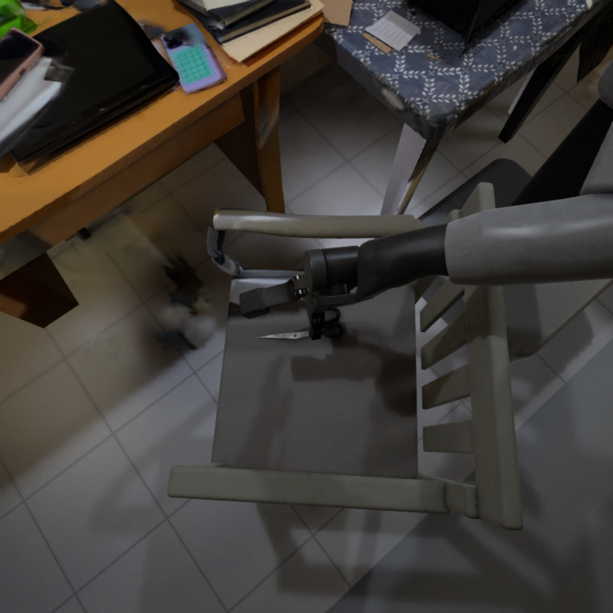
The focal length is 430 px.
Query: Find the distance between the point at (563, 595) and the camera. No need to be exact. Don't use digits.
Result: one hundred twenty-three centimetres
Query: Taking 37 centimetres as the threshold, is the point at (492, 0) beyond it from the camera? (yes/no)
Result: yes
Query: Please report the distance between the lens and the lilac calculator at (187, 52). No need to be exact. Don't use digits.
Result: eighty-two centimetres
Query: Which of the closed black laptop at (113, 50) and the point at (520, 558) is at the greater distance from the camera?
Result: the point at (520, 558)
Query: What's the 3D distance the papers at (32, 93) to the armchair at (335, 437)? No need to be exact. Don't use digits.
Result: eighty-five centimetres
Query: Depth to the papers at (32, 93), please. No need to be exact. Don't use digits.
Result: seventy-five centimetres
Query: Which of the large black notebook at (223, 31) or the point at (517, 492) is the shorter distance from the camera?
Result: the point at (517, 492)
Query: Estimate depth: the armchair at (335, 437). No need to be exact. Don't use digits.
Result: ninety centimetres
